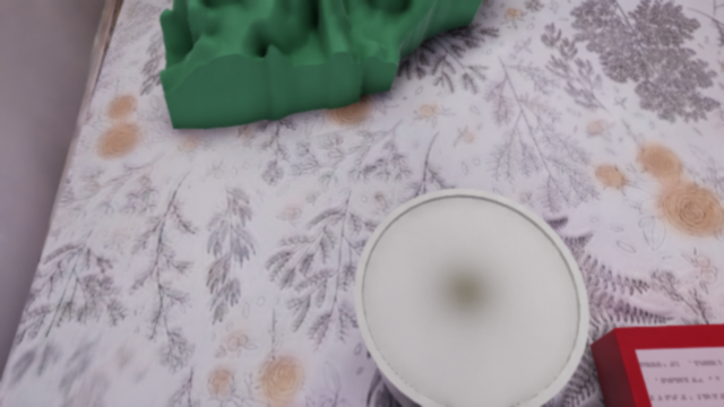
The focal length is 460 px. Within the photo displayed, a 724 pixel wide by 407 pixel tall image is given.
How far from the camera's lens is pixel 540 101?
378 millimetres

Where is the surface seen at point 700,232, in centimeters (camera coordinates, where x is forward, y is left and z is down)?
(31.0, -22.9, 2.0)

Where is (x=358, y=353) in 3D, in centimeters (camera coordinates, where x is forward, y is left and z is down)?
(29.2, 0.3, 9.6)

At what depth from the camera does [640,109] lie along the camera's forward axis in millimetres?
365

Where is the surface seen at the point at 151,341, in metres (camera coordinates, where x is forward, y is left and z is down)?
(0.308, 0.142, 0.093)

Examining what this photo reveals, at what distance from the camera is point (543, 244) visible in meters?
0.21

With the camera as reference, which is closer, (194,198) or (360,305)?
(360,305)

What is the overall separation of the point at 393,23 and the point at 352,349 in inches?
10.28

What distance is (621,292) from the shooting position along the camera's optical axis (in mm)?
295

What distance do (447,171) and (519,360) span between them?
0.19 metres

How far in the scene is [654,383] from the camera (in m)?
0.23

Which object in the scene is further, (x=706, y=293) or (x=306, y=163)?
(x=306, y=163)

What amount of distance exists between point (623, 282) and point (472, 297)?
153 millimetres

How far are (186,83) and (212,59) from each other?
1.31 inches

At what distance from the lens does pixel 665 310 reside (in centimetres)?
28.7

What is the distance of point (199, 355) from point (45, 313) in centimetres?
12.3

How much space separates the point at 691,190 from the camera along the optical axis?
12.81 inches

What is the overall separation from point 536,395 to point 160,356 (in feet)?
0.78

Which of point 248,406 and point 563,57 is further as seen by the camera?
point 563,57

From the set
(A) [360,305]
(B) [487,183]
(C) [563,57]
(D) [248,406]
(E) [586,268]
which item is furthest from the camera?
(C) [563,57]

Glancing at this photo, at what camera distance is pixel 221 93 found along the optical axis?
371mm

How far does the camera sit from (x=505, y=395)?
184 millimetres

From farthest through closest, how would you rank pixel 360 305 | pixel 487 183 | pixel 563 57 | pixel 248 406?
1. pixel 563 57
2. pixel 487 183
3. pixel 248 406
4. pixel 360 305
